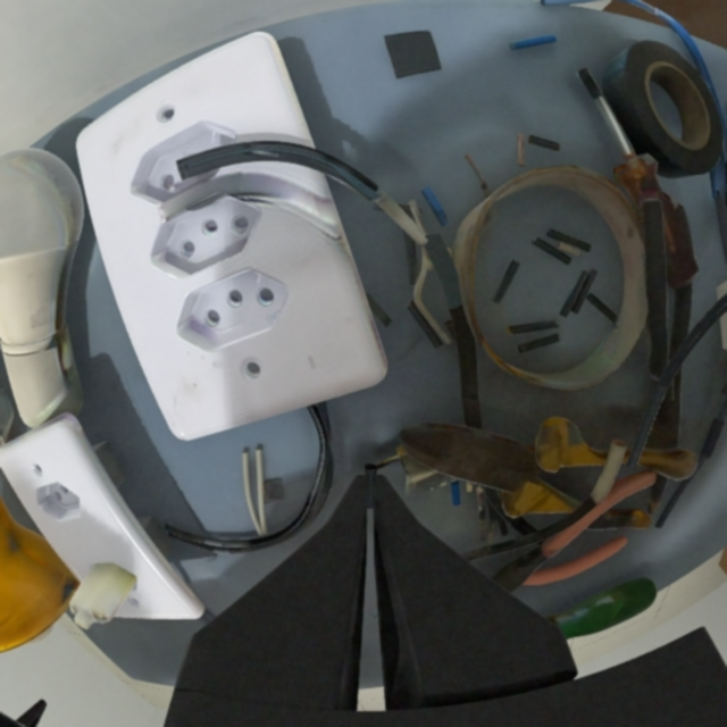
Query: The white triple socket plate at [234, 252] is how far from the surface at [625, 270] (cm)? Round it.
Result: 15 centimeters.
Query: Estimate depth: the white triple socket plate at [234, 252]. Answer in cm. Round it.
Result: 10 centimeters.
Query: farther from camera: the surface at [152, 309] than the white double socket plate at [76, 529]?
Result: No.
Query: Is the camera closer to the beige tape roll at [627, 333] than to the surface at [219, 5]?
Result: Yes.
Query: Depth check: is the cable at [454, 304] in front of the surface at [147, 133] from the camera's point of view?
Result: No.
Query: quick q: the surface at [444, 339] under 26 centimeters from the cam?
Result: Yes.
